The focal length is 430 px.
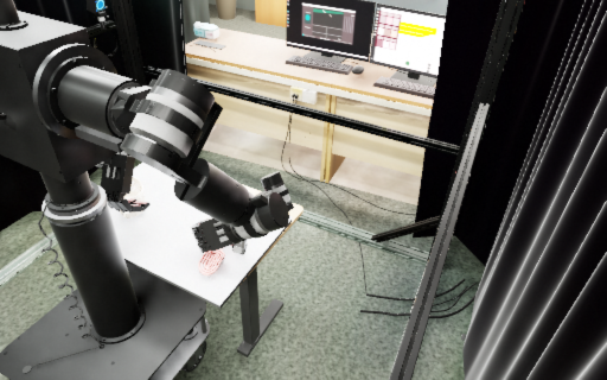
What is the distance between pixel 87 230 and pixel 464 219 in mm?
2012

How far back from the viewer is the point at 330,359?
201.9cm

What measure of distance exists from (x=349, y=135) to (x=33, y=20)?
6.663 ft

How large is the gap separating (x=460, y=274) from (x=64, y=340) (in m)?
1.97

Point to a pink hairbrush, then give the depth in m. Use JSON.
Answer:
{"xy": [217, 263], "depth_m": 1.513}

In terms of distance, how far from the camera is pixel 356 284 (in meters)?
2.38

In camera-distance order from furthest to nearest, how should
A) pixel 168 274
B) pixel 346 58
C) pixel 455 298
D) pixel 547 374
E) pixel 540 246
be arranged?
pixel 346 58 > pixel 455 298 > pixel 168 274 > pixel 540 246 > pixel 547 374

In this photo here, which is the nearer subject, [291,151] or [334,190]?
[334,190]

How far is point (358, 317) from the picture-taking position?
7.240ft

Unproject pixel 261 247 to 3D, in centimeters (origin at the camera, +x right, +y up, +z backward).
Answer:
(-15.9, -21.7, -163.2)

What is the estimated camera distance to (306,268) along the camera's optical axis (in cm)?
245.5

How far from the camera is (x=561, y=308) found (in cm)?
86.4

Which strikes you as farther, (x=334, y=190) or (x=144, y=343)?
(x=334, y=190)

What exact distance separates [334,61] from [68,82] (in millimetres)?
2181

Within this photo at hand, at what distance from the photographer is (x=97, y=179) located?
3.05 meters

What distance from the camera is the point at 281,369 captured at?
196.8 cm

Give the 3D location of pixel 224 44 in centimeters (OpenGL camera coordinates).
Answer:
(-57.0, 104.9, -312.7)

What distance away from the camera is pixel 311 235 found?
8.767 ft
